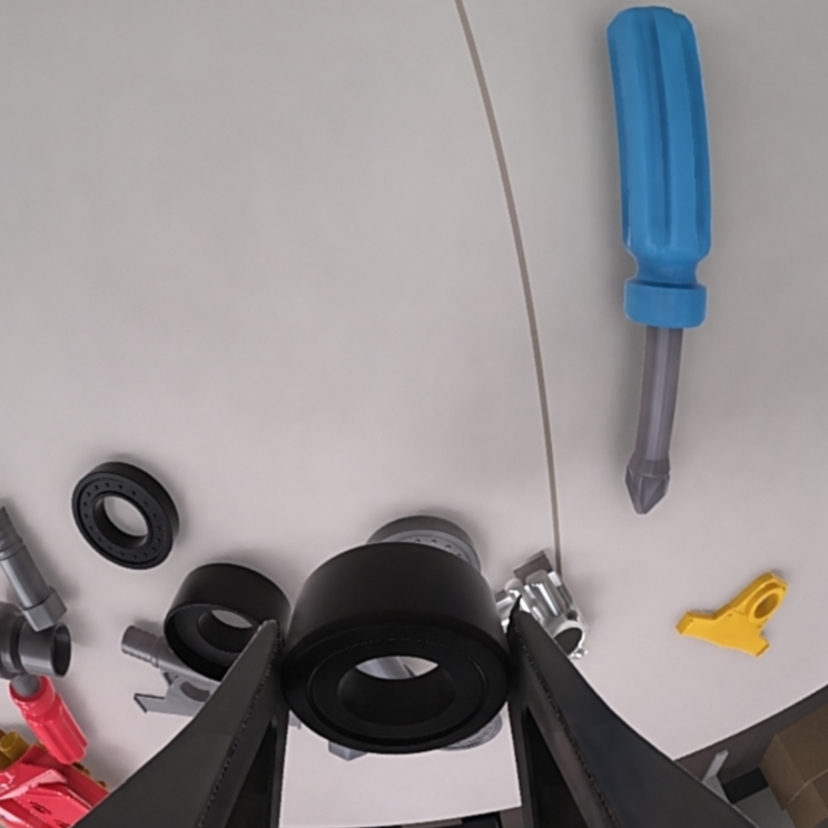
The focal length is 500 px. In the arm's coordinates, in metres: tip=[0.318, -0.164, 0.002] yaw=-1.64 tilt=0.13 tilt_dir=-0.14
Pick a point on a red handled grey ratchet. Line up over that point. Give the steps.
Red handled grey ratchet: pixel (7, 630)
Going straight down, the gripper lands at: (392, 487)
Error right in the image ≈ -0.173 m
Error up in the image ≈ -0.068 m
Image right, in the arm's axes = (cos(yaw), sin(yaw)) = (cos(-1.64), sin(-1.64)) = (-0.069, -0.998)
Image up, in the arm's axes = (-sin(yaw), cos(yaw)) = (0.998, -0.069)
Move = error right × image right + error up × image up = -0.173 × (-0.069, -0.998) + (-0.068) × (0.998, -0.069) = (-0.056, 0.177) m
New position = tip + move = (0.318, -0.164) + (-0.056, 0.177) = (0.262, 0.013) m
Distance to move = √((-0.056)² + 0.177²) = 0.186 m
Lined up already (within 0.02 m)? 0.186 ≥ 0.02, so no
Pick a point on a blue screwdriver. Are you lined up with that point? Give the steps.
Blue screwdriver: pixel (646, 110)
Going straight down, the gripper lands at: (392, 487)
Error right in the image ≈ 0.063 m
Error up in the image ≈ 0.113 m
Image right, in the arm's axes = (cos(yaw), sin(yaw)) = (cos(-1.64), sin(-1.64)) = (-0.069, -0.998)
Image up, in the arm's axes = (-sin(yaw), cos(yaw)) = (0.998, -0.069)
Move = error right × image right + error up × image up = 0.063 × (-0.069, -0.998) + 0.113 × (0.998, -0.069) = (0.108, -0.071) m
New position = tip + move = (0.318, -0.164) + (0.108, -0.071) = (0.426, -0.235) m
Distance to move = √(0.108² + (-0.071)²) = 0.129 m
Lined up (within 0.02 m)? 0.129 ≥ 0.02, so no
